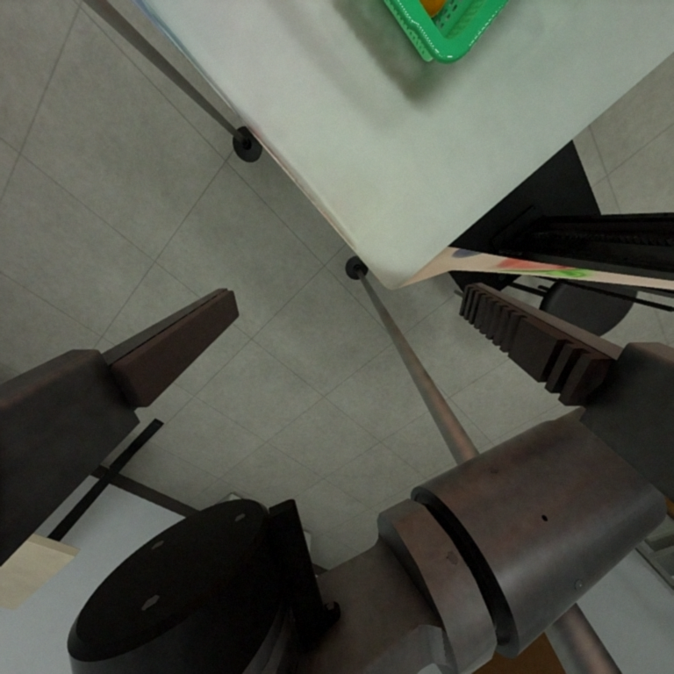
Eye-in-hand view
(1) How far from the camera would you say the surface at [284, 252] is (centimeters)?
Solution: 117.4 centimetres
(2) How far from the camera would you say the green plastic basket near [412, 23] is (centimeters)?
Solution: 27.6 centimetres
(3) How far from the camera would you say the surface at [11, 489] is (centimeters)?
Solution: 3.3 centimetres
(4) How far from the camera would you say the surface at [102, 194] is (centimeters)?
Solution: 105.2 centimetres
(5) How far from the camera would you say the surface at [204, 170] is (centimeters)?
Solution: 102.3 centimetres
